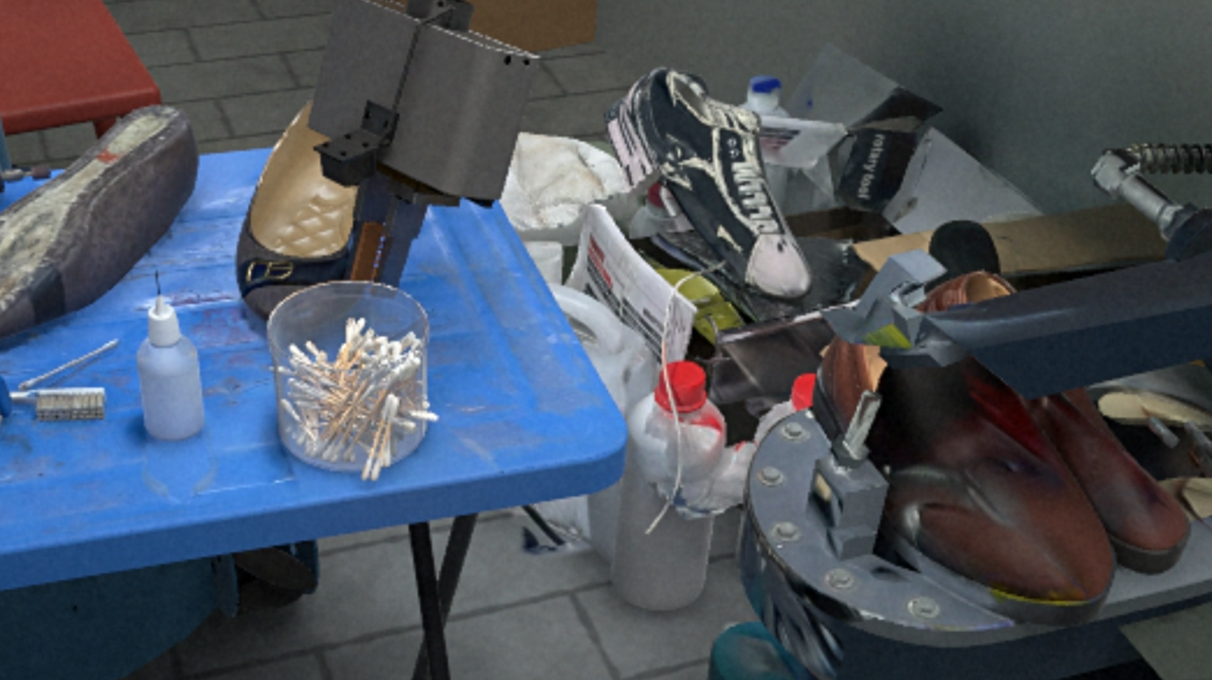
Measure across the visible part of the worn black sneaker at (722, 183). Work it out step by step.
Physical size ~ 10.8 cm
Opposite edges: (691, 225), (759, 136)
Size in pixels = sqrt((759 - 691)**2 + (225 - 136)**2) = 112 px
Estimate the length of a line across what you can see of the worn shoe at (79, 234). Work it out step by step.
Physical size ~ 8.2 cm
Opposite edges: (41, 186), (117, 282)
Size in pixels = sqrt((117 - 41)**2 + (282 - 186)**2) = 122 px
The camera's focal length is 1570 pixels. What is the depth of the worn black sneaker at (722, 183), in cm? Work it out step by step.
Distance = focal length * physical size / size in pixels = 1570 * 10.8 / 112 = 151.4 cm
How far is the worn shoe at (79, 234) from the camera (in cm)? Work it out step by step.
Distance = focal length * physical size / size in pixels = 1570 * 8.2 / 122 = 105.5 cm
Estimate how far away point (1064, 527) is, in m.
1.01
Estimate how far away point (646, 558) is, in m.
1.50
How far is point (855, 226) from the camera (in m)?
1.79
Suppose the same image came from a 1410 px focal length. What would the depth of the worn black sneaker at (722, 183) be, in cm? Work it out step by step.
Distance = focal length * physical size / size in pixels = 1410 * 10.8 / 112 = 136.0 cm
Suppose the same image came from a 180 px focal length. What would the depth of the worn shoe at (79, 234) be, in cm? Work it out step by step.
Distance = focal length * physical size / size in pixels = 180 * 8.2 / 122 = 12.1 cm
